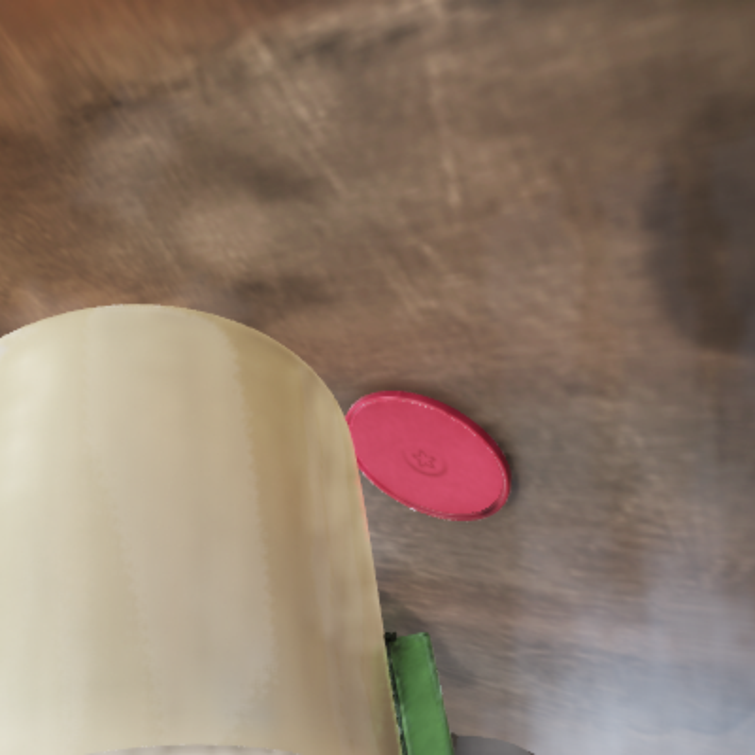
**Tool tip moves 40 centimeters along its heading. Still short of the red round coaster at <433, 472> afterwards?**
no

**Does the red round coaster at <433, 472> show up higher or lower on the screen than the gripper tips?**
higher

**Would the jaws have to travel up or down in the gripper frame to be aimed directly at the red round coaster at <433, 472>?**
down

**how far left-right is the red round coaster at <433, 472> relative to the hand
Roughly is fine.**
6 centimeters to the right

